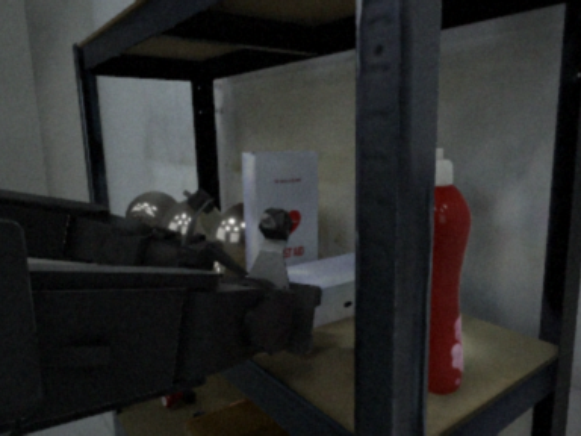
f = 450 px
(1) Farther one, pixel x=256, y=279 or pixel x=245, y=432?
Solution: Pixel x=245, y=432.
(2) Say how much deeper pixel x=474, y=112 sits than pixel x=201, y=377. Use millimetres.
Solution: 306 millimetres.
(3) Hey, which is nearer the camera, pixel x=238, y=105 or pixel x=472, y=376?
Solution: Pixel x=472, y=376.
